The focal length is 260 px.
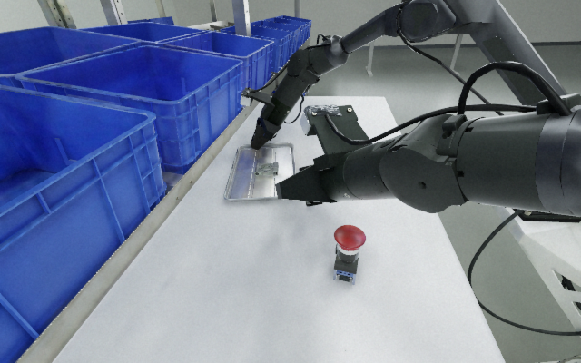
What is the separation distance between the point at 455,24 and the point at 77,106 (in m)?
0.592

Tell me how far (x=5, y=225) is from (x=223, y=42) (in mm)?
1196

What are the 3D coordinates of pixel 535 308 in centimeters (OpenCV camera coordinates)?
(98.2, 50.8, 105.9)

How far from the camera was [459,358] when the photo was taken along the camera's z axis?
279 millimetres

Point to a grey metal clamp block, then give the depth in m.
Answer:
[259,166], 0.592 m

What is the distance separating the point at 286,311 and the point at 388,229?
218 millimetres

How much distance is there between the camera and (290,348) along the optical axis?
0.294m

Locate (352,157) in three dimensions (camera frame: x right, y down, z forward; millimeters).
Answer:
(64, -25, 272)

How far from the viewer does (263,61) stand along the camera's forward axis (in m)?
1.078

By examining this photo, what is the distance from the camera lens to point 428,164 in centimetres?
17.6

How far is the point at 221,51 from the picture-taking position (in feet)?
4.071

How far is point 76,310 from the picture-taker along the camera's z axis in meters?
0.320

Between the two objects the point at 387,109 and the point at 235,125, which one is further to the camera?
the point at 387,109

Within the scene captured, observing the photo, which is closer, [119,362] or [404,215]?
[119,362]

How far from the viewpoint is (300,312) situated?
32.7 centimetres

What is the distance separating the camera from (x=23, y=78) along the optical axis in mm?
481

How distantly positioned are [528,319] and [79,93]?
1.578 meters
